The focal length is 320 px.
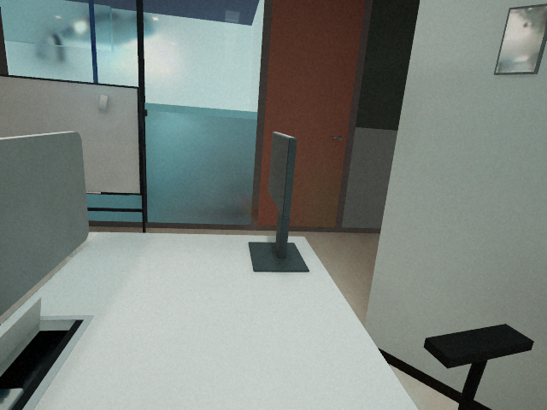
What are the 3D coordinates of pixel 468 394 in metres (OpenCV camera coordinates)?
(0.484, 0.469, 0.805)

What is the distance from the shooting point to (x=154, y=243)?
1041 millimetres

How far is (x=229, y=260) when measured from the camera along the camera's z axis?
0.955m

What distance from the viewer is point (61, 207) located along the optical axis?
0.819 meters

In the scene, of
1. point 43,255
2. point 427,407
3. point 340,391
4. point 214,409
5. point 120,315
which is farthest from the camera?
point 427,407

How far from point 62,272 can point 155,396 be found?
497 millimetres

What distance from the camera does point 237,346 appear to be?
60.3 centimetres

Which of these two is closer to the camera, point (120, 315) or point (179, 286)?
point (120, 315)

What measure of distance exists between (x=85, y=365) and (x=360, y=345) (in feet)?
1.597

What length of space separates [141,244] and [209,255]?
0.228m

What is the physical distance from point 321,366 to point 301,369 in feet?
0.125

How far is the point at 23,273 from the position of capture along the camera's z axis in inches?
26.40

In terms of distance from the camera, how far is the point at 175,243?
104.8 centimetres

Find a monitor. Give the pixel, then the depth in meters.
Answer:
[280, 181], 0.865 meters

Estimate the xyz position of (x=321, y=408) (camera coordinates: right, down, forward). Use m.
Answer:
(0.072, 0.305, 0.486)

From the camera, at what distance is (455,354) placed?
2.320 feet

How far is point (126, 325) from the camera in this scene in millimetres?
635

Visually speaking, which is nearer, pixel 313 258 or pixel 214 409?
pixel 214 409
